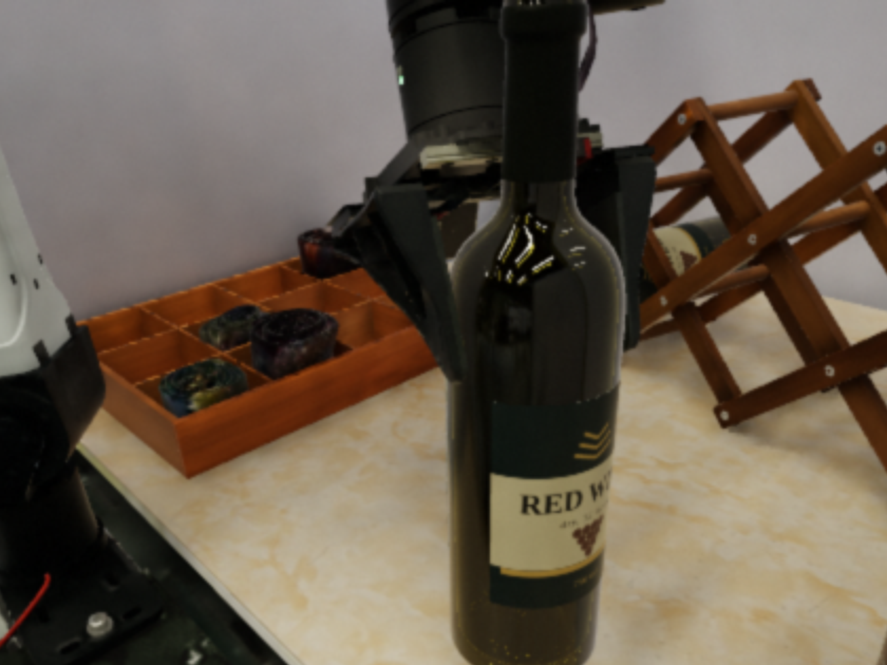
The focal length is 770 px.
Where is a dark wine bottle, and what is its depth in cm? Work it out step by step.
Position in the image: (505, 539)
Edges: (462, 338), (622, 344)
Apparent span = √((622 − 462)² + (344 − 338)²) = 160 px
Physical span ≈ 6.4 cm
Depth = focal length × physical span ÷ apparent span = 770 × 6.4 ÷ 160 = 30.8 cm
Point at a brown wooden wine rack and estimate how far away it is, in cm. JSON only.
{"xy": [733, 408], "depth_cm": 59.4}
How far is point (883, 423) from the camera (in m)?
0.495
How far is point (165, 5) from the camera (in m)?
0.725
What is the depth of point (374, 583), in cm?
47.5
